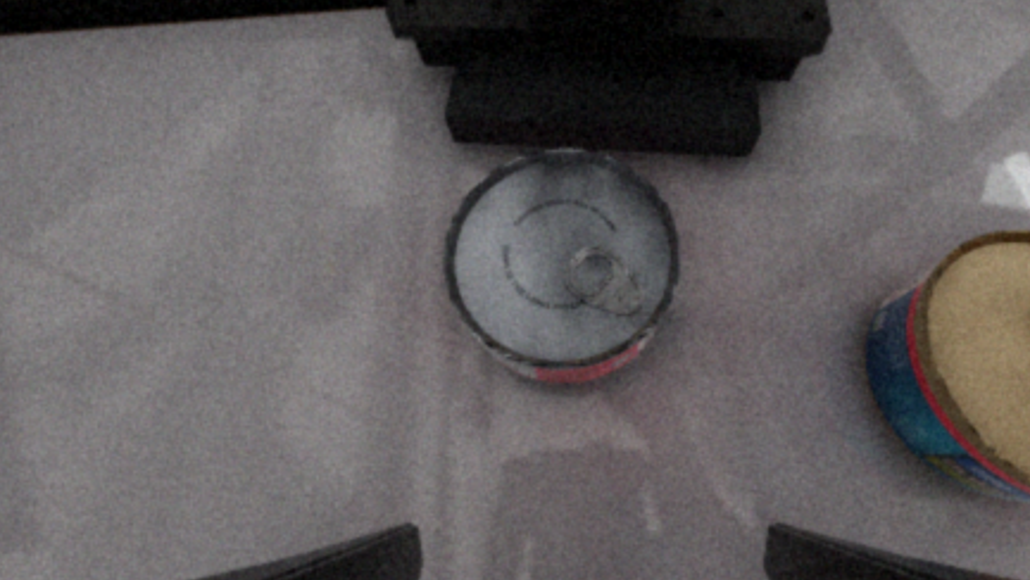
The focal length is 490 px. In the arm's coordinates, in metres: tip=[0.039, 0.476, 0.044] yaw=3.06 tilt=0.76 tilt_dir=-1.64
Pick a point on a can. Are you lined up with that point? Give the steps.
Can: at (581, 372)
Where the gripper would land if lowered vertically: (591, 512)
Offset right in the image ≈ -0.003 m
Offset up in the image ≈ 0.044 m
Image right, in the arm's axes = (cos(yaw), sin(yaw)) = (cos(3.06), sin(3.06)) = (-0.997, 0.082)
Image up, in the arm's axes = (-sin(yaw), cos(yaw)) = (-0.082, -0.997)
Move = offset right × image right + offset up × image up = -0.003 × (-0.997, 0.082) + 0.044 × (-0.082, -0.997) = (-0.001, -0.044) m
Goal = tip + move = (0.039, 0.476) + (-0.001, -0.044) = (0.038, 0.432) m
Distance to move = √((-0.001)² + (-0.044)²) = 0.044 m
Lined up (within 0.02 m)? 0.044 ≥ 0.02, so no
